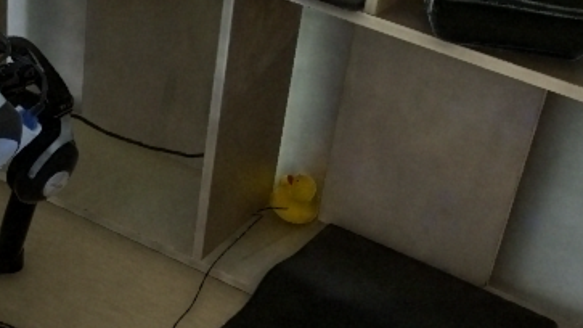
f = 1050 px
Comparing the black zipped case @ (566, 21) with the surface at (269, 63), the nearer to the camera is the black zipped case @ (566, 21).
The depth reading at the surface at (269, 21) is 1.52 m.
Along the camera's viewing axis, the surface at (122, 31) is 1.80 m out.
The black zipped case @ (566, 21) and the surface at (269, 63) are 0.50 m apart.
